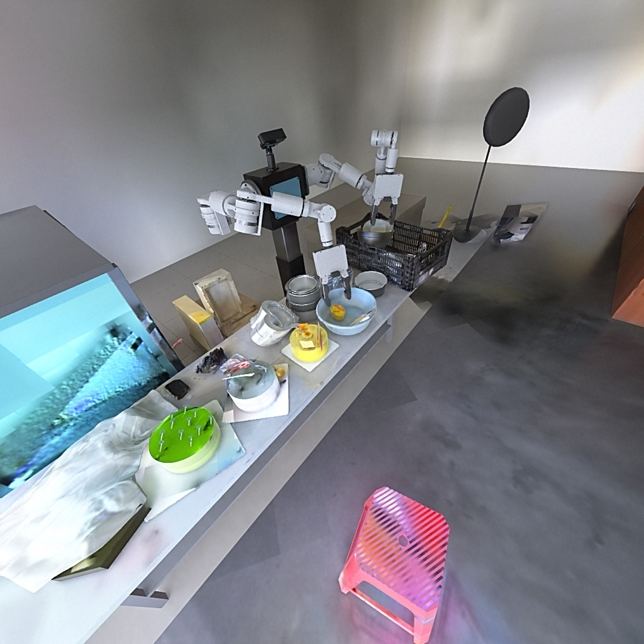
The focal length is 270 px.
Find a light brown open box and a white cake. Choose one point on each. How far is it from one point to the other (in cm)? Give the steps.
Light brown open box: pixel (224, 302), depth ≈ 195.9 cm
White cake: pixel (265, 392), depth ≈ 104.8 cm
Offset across the image ≈ 63.6 cm
Depth offset = 195.9 - 104.8 = 91.1 cm
Distance = √(offset across the image² + depth offset²) = √(63.6² + 91.1²) = 111.1 cm
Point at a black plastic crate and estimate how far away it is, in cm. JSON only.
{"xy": [409, 282], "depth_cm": 155.4}
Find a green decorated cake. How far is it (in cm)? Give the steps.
Location: (192, 450)
Opposite edges: (157, 426), (198, 486)
Apparent size = √((198 - 157)² + (486 - 426)²) = 73 px
True size ≈ 26.4 cm
Distance from the camera = focal length × true size / apparent size = 270 × 26.4 / 73 = 97.6 cm
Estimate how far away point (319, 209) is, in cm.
113.1
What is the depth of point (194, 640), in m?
1.10
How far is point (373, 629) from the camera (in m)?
1.08
